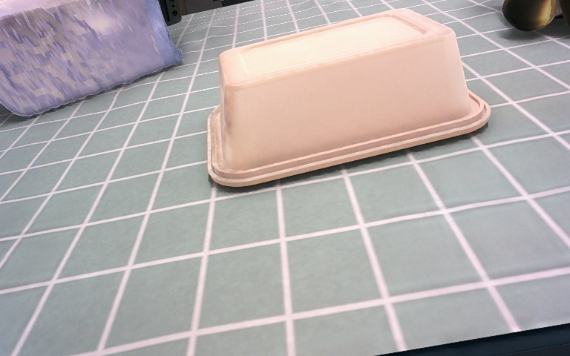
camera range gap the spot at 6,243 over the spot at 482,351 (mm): 110
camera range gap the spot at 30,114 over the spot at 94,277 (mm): 228
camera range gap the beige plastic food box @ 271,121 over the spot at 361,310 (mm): 85
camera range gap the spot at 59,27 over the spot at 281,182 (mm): 165
